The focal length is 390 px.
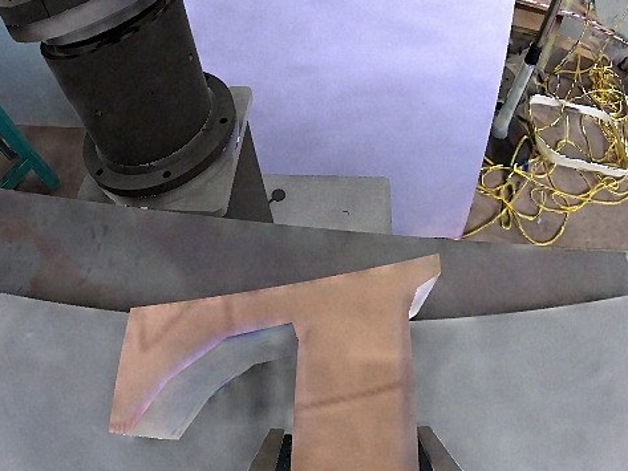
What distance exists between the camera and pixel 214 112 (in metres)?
0.28

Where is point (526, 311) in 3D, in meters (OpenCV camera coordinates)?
(0.108, 0.041, 0.176)

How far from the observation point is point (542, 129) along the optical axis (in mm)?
1193

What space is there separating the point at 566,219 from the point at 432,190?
507 mm

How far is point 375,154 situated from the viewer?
0.88 metres

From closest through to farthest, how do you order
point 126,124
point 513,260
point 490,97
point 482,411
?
point 482,411, point 513,260, point 126,124, point 490,97

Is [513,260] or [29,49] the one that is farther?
[29,49]

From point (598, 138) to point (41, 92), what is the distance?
7.284 feet

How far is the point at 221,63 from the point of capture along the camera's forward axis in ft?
2.55

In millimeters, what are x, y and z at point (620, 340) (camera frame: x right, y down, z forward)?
(163, 62, 158)

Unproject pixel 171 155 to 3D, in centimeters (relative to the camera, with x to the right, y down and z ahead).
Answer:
(-10.2, -5.5, 26.0)

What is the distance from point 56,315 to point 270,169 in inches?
31.08

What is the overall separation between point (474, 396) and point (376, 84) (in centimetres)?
73.2

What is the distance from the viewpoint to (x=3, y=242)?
8.26 inches

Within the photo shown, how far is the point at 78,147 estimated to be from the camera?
50.56 inches

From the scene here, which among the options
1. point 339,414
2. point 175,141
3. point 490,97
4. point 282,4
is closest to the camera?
point 339,414

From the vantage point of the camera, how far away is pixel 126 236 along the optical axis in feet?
0.68

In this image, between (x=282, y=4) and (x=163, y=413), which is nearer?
(x=163, y=413)

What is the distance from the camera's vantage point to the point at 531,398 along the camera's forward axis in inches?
5.97

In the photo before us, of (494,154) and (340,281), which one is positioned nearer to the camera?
(340,281)

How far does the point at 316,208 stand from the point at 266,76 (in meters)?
0.32

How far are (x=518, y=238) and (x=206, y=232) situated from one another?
1045 millimetres

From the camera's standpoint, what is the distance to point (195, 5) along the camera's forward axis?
71.0cm
